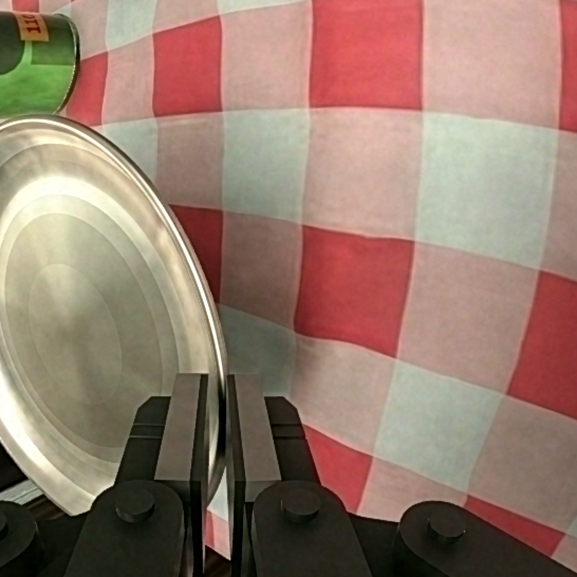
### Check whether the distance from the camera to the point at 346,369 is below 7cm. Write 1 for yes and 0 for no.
0

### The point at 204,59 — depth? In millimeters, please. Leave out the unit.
166

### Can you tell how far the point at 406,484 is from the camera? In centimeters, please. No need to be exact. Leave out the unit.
16

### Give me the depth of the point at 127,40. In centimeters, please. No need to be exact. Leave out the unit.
19

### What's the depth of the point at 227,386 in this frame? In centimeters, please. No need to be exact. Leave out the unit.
8

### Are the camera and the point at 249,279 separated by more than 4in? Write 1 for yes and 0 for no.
1

